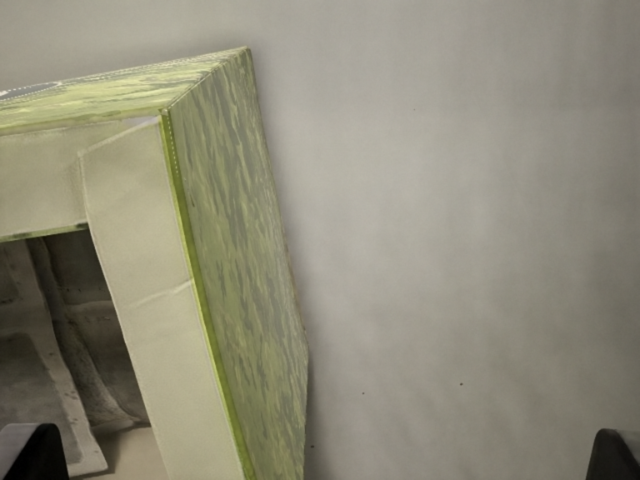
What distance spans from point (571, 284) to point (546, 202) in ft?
0.13

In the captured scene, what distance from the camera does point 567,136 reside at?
0.815 feet

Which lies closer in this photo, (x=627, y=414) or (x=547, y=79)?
(x=547, y=79)

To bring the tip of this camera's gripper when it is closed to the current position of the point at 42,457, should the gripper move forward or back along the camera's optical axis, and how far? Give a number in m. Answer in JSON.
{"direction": "back", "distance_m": 0.018}

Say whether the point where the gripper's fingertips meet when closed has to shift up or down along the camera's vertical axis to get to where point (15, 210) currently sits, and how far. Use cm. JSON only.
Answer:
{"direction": "up", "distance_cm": 3.7}

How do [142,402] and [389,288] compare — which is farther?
[389,288]

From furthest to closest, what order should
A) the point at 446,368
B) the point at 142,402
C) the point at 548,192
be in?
the point at 446,368 → the point at 548,192 → the point at 142,402

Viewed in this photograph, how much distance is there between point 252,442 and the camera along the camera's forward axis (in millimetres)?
159

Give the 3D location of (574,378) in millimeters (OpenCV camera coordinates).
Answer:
(114, 62, 291)

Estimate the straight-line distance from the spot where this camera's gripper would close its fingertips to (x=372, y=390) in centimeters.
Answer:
19.2

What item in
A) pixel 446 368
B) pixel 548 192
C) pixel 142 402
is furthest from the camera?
pixel 446 368

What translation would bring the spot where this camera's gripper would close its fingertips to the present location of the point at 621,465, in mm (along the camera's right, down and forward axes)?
(40, -2, -22)

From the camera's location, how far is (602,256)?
0.27 meters

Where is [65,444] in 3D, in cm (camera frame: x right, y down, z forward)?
(-8.6, 6.9, 21.9)

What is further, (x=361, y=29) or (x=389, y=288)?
(x=389, y=288)

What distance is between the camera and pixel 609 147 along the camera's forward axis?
0.25m

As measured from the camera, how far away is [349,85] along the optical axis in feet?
0.79

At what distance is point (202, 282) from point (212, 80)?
0.06 m

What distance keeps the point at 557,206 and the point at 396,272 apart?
0.07 meters

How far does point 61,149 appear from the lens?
12.7cm

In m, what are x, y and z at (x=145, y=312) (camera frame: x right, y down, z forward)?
(-0.036, 0.015, 0.135)

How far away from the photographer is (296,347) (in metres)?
0.25

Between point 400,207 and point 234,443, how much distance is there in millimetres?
134

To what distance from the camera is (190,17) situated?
0.23 m

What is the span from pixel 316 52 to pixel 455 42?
0.166 ft

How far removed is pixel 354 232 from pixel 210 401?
0.13m

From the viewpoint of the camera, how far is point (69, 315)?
214mm
